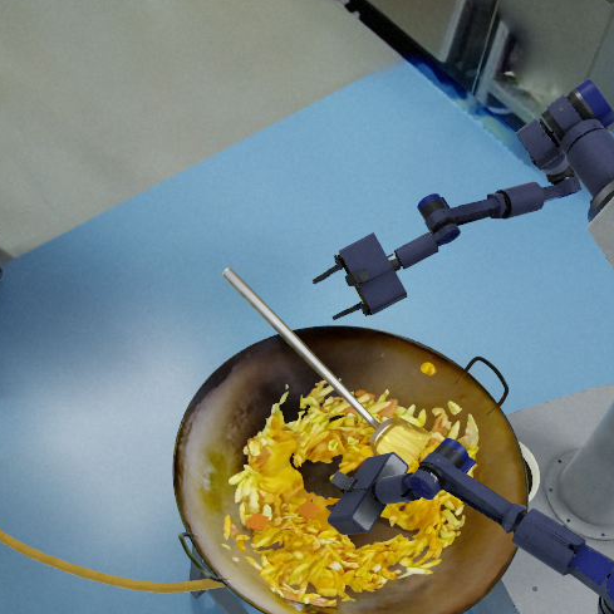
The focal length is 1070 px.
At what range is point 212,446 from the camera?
2.01 m

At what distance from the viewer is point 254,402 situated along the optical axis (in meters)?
2.09

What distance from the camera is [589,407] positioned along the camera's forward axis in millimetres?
2766

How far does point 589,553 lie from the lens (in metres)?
1.60

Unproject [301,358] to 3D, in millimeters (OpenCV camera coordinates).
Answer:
(-10, 103, 2125)

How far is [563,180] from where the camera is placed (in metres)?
2.39

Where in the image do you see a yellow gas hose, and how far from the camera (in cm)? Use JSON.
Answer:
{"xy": [158, 585], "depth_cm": 230.4}

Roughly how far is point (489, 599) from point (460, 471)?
98.0cm

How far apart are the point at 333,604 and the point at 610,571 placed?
525mm

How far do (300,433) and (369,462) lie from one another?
0.24m

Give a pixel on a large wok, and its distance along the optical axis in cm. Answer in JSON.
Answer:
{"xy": [209, 433], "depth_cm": 200.8}

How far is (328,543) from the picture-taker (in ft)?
6.54

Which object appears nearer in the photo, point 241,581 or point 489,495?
point 489,495

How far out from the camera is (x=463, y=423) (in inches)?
82.03

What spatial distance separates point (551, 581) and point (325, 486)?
0.70m

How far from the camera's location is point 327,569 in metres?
1.94

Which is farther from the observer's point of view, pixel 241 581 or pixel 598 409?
pixel 598 409

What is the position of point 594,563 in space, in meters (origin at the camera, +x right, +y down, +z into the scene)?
(0.430, 0.383, 1.589)

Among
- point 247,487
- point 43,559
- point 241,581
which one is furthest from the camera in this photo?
point 43,559

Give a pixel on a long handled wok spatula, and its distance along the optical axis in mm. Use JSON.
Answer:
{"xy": [389, 436], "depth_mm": 2095}
